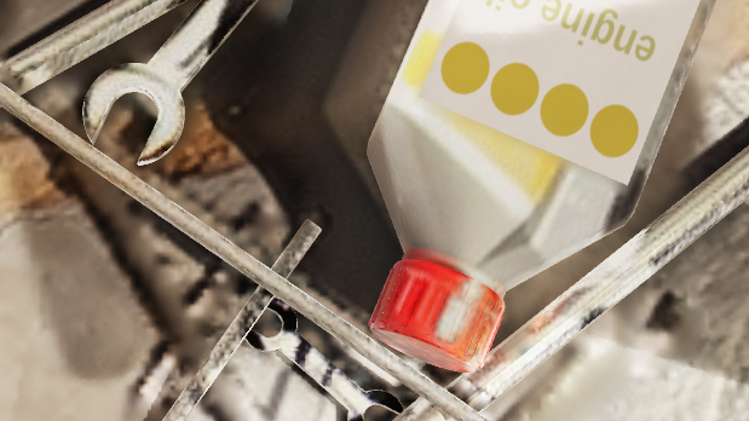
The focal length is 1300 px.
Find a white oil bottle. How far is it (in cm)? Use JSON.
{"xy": [541, 150], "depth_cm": 37.3}
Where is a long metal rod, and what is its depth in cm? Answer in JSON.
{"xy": [113, 23], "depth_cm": 41.7}
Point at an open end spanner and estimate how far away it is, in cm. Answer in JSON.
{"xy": [159, 81], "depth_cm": 42.5}
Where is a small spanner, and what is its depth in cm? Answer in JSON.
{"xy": [338, 388], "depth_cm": 41.3}
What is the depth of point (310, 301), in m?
0.399
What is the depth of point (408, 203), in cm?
38.4
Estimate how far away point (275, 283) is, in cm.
40.0
